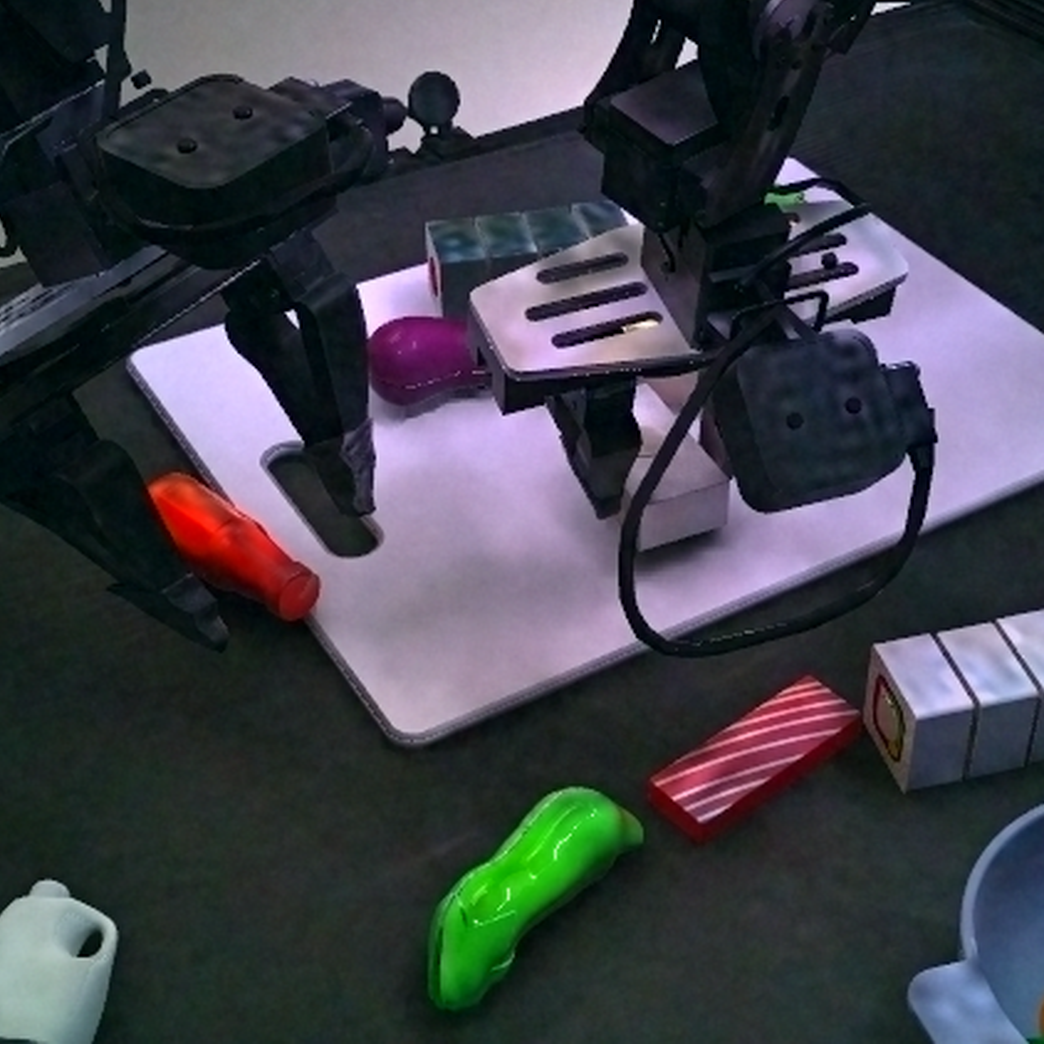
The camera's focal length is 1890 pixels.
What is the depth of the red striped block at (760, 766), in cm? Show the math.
Actual span ≈ 2.8 cm
Endpoints: (733, 725), (779, 793)
Apparent span = √((779 − 733)² + (793 − 725)²) = 82 px
Depth = focal length × actual span / apparent span = 1890 × 2.8 / 82 = 64.5 cm
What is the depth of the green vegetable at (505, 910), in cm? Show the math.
Actual span ≈ 7.7 cm
Endpoints: (440, 974), (616, 804)
Apparent span = √((616 − 440)² + (974 − 804)²) = 245 px
Depth = focal length × actual span / apparent span = 1890 × 7.7 / 245 = 59.4 cm
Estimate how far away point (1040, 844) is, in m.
0.566
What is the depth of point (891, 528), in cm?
73.9
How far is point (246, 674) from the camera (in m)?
0.681
